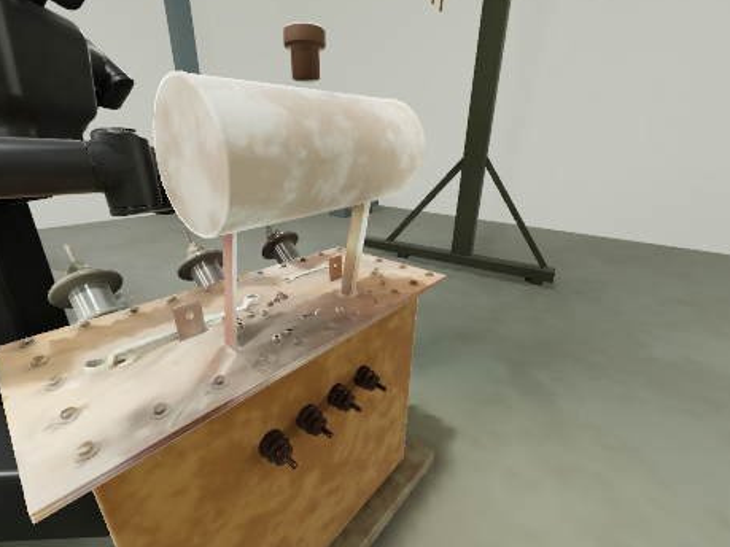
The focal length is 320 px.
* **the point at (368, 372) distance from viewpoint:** 697 millimetres.
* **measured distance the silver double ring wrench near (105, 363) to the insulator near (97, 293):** 294 millimetres.
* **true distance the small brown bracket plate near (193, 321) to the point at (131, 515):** 262 millimetres.
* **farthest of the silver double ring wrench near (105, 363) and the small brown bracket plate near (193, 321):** The small brown bracket plate.
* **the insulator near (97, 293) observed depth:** 646 millimetres.
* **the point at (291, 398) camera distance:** 563 millimetres.
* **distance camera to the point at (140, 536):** 401 millimetres.
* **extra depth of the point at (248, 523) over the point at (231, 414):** 89 millimetres.
